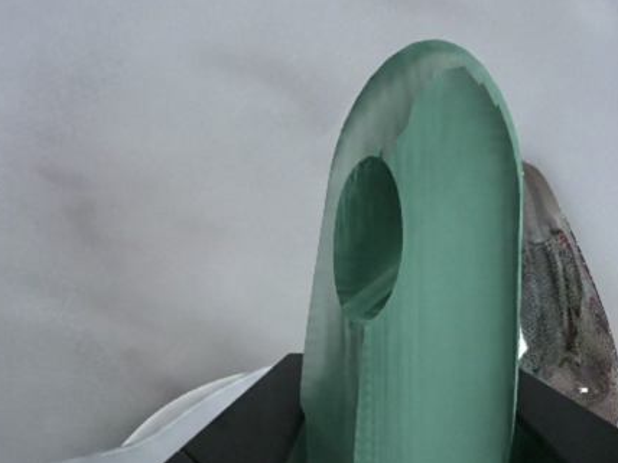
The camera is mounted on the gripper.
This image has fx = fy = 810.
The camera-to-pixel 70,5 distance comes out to 36.0 centimeters.
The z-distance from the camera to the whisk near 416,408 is 7.3 centimeters.
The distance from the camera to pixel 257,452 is 7.6 centimeters.
